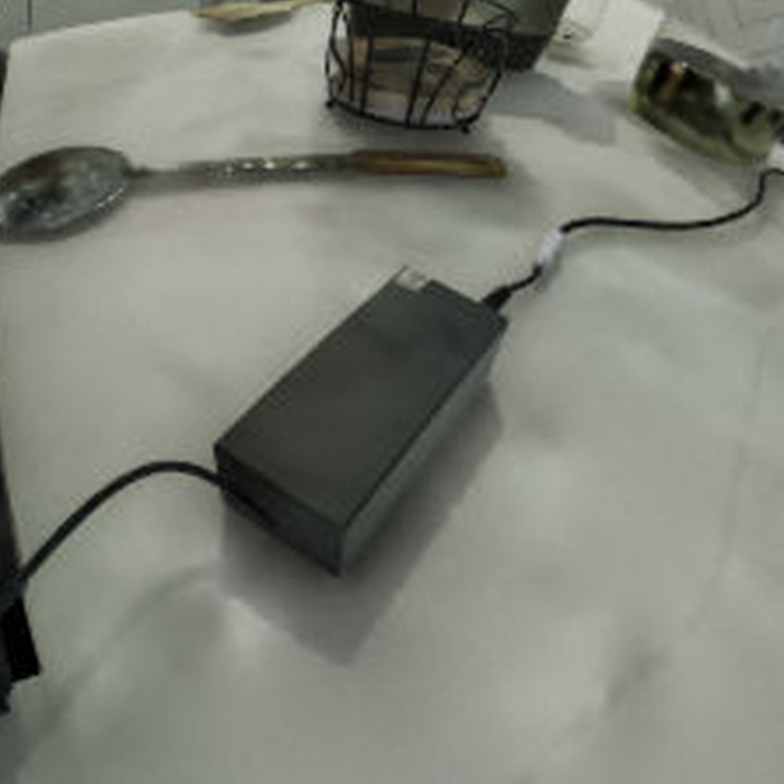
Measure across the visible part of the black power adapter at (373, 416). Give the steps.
Physical span ≈ 5.1 cm
Opposite edges: (298, 360), (426, 455)
Apparent span = √((426 - 298)² + (455 - 360)²) = 159 px
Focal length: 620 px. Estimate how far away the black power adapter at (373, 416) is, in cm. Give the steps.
Depth = focal length × physical span / apparent span = 620 × 5.1 / 159 = 19.9 cm
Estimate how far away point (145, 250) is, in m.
0.249
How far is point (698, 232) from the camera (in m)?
0.390
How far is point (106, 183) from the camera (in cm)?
26.6
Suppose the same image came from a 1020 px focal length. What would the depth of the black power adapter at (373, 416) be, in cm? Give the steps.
Depth = focal length × physical span / apparent span = 1020 × 5.1 / 159 = 32.7 cm
